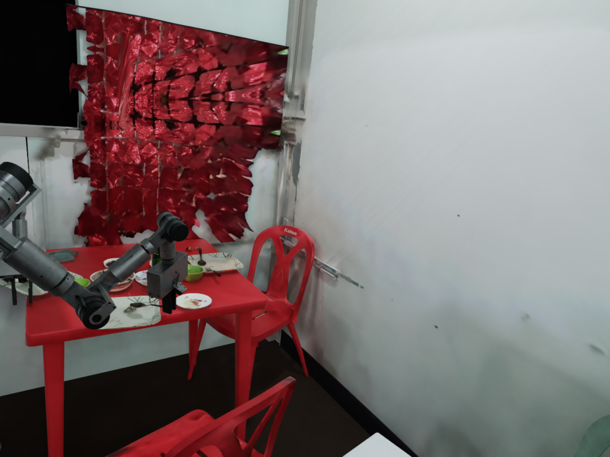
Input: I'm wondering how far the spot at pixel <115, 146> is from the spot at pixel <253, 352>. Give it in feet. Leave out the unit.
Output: 3.6
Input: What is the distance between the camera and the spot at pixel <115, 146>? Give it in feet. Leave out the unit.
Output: 6.2
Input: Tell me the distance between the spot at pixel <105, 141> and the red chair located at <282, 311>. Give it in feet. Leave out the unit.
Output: 3.8
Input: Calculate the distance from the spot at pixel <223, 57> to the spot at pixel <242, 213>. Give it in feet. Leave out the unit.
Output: 2.6
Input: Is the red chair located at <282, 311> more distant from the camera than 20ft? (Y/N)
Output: N.
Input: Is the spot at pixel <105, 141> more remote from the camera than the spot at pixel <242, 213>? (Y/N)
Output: N.
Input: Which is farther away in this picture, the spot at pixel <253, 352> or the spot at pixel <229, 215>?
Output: spot at pixel <229, 215>
